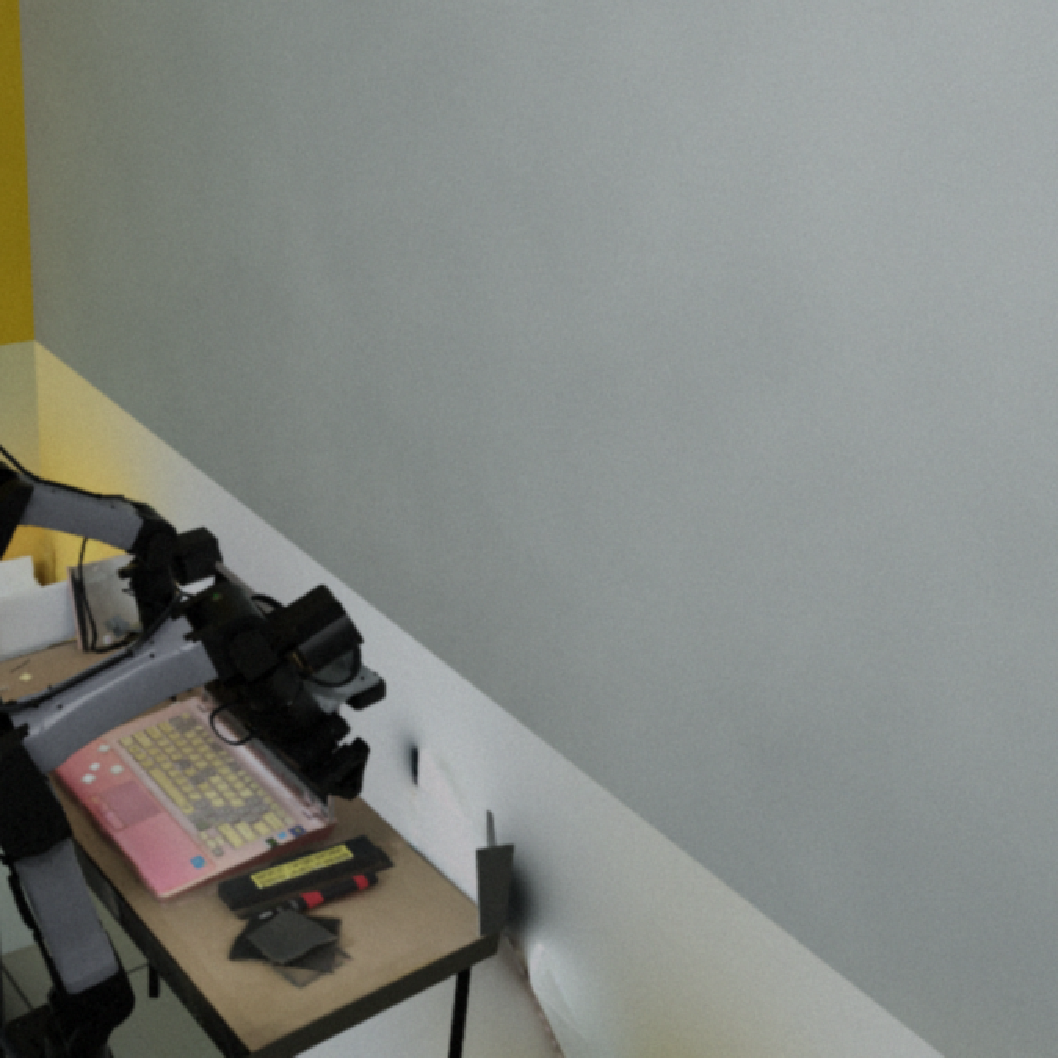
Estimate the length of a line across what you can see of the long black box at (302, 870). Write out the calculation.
True span ≈ 20.8 cm
Edge pixels: (220, 898), (375, 846)
Apparent span = √((375 − 220)² + (898 − 846)²) = 163 px
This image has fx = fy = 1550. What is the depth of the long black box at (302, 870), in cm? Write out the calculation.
Depth = focal length × true span ÷ apparent span = 1550 × 20.8 ÷ 163 = 197.8 cm
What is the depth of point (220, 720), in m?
2.19
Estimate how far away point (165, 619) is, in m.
1.47
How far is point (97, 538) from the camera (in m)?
2.09
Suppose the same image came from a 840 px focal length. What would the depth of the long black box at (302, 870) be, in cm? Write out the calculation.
Depth = focal length × true span ÷ apparent span = 840 × 20.8 ÷ 163 = 107.2 cm
